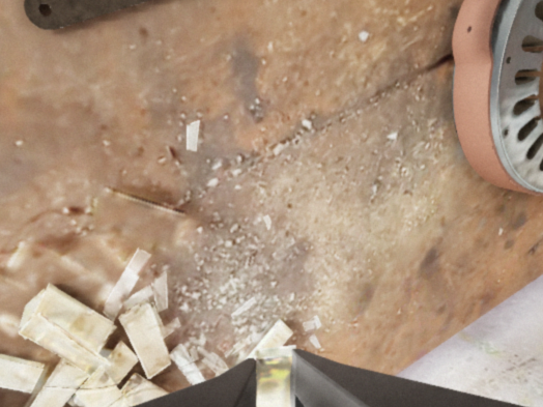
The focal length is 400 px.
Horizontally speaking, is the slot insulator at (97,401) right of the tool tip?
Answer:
No.
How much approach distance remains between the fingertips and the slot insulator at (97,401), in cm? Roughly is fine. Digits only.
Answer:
7
